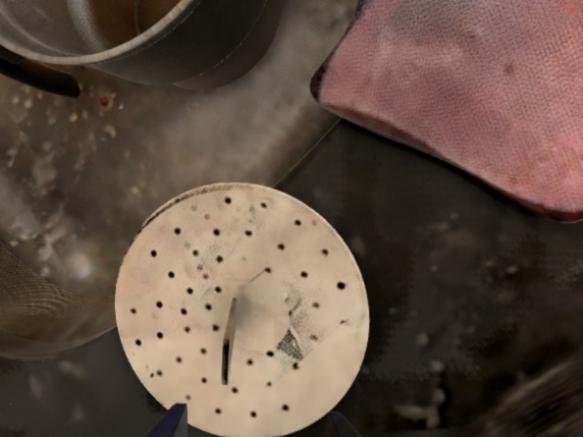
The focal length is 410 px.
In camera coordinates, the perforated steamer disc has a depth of 0.183 meters.
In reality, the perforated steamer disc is 0.119 meters wide.
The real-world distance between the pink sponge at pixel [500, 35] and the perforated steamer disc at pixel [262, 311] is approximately 0.139 meters.
